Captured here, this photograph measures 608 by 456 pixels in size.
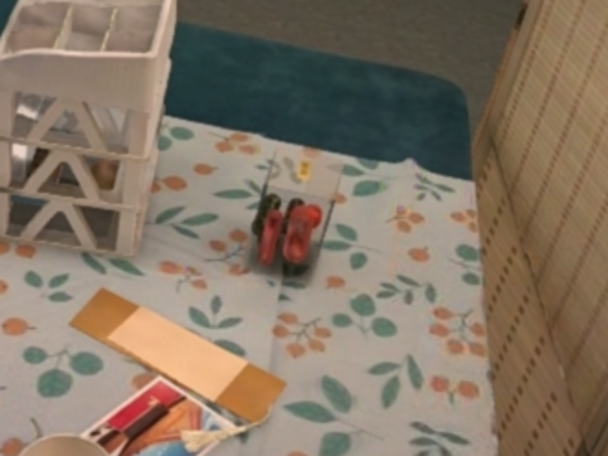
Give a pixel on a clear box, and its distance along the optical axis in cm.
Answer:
[276,236], 119.7 cm

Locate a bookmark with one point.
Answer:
(250, 392)

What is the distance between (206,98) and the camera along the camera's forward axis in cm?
150.7

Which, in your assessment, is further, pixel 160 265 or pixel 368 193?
pixel 368 193

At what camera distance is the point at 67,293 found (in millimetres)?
1147

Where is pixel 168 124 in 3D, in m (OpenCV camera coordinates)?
(-0.172, -0.131, 1.436)

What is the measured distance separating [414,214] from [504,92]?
38.5cm

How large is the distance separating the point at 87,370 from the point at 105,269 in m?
0.149

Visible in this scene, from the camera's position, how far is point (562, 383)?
5.059ft

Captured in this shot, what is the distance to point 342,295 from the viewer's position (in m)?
1.226

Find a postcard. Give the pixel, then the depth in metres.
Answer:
(129, 445), 1.003 metres

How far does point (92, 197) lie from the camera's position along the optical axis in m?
1.161

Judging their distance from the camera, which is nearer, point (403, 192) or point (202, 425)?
point (202, 425)

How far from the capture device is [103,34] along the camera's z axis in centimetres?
118.7

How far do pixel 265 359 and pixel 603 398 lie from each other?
54.0 centimetres

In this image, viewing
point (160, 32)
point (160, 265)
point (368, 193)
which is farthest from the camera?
point (368, 193)

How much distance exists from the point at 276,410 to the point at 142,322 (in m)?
0.165

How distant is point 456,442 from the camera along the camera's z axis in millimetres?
1081

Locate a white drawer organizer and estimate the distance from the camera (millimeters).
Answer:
(45, 79), 1080 millimeters

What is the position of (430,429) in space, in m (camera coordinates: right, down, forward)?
(0.121, 0.191, 1.088)

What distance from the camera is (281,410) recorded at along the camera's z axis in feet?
3.520
